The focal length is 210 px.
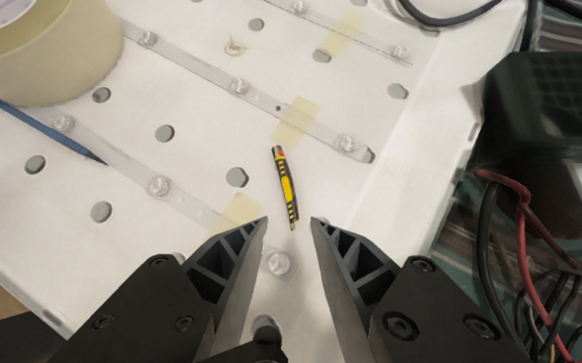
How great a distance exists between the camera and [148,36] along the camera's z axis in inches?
8.03

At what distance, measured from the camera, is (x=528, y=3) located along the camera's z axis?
0.20 metres

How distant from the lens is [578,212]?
143 mm

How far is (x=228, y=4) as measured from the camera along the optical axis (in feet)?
0.73

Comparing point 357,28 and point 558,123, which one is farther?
point 357,28

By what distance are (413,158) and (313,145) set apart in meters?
0.08

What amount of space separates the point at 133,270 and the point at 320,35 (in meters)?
0.26

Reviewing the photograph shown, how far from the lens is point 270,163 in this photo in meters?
0.18

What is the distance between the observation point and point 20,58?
15.0cm

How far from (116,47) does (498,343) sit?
30.0 centimetres

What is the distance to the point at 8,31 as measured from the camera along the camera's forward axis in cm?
14.9

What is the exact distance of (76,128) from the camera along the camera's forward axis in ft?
0.60

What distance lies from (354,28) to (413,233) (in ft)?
0.66

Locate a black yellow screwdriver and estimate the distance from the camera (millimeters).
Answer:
[294,214], 158 millimeters

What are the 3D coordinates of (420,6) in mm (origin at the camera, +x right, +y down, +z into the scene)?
(131, -179, 222)

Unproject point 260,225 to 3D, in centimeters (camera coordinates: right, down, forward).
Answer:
(-1.4, 2.0, 9.9)

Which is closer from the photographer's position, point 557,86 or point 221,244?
point 221,244

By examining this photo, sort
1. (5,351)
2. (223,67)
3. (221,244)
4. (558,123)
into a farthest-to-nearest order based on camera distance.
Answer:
(5,351), (223,67), (558,123), (221,244)
